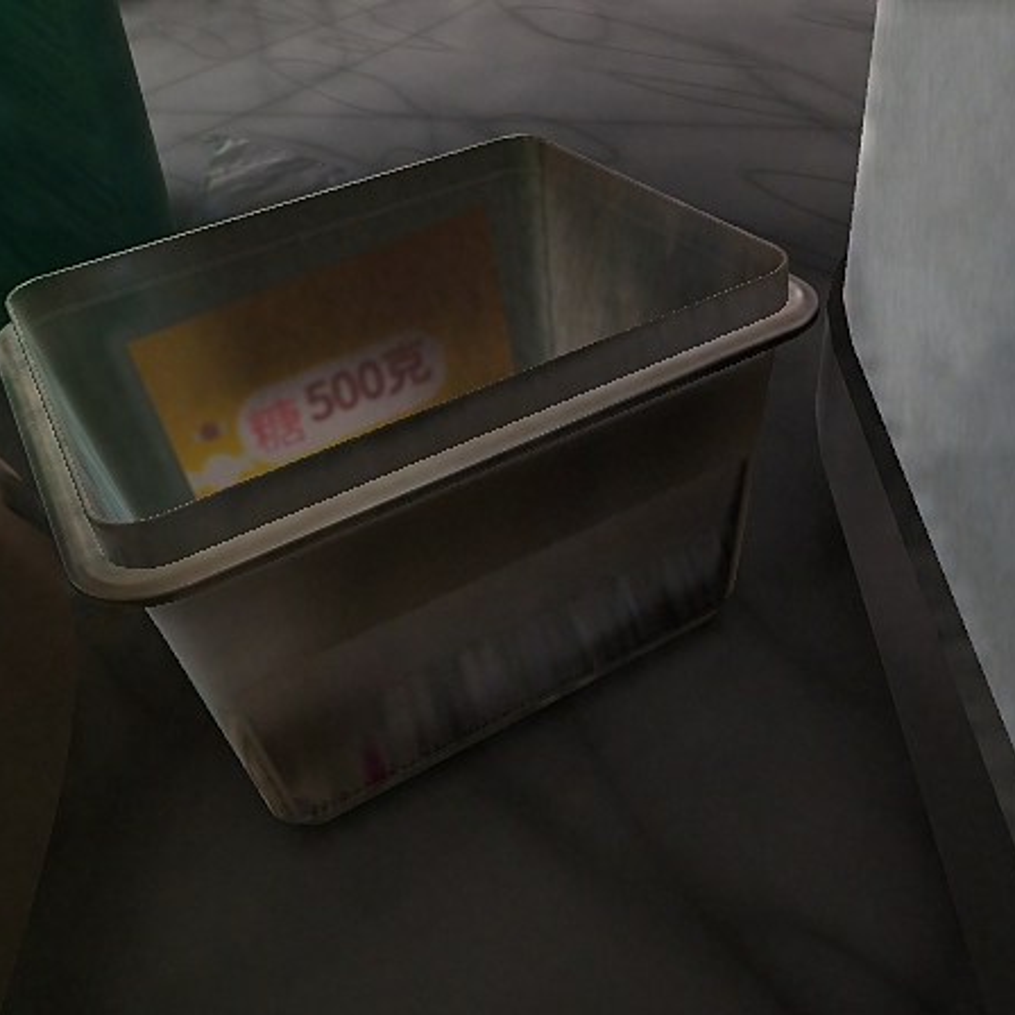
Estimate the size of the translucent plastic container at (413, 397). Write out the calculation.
True span ≈ 18.3 cm
Opposite edges: (72, 585), (774, 356)
Span in pixels = sqrt((774 - 72)^2 + (585 - 356)^2) = 738 px
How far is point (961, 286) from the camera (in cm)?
19.4
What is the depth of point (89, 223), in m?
0.548
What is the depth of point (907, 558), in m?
0.227
